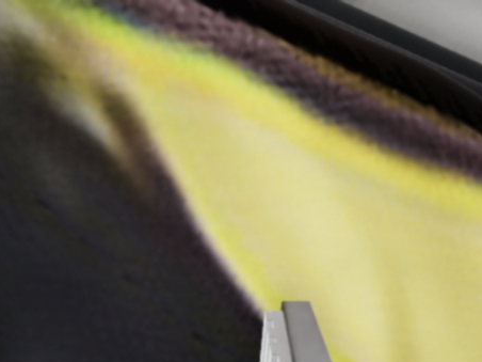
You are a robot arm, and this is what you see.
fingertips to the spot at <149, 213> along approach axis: 0.022 metres
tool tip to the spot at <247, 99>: 0.054 metres
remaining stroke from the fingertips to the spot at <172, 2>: 0.047 metres
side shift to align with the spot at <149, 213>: right: 0.004 metres
